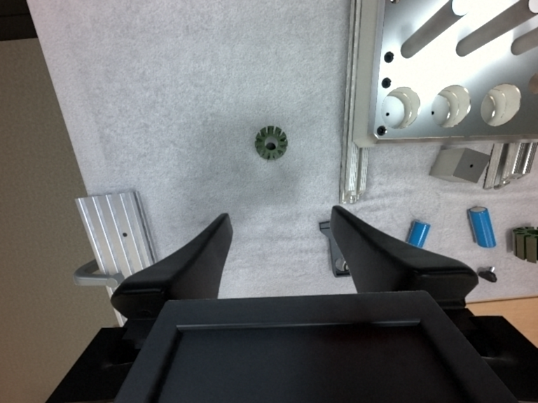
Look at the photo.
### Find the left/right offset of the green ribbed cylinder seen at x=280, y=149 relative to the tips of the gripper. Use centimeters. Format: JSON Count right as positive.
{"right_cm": 0.5}

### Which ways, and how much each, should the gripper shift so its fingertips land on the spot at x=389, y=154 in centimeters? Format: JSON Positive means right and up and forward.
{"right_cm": 16.8, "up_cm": 1.2, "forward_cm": 14.0}

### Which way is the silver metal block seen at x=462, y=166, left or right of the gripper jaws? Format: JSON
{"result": "right"}

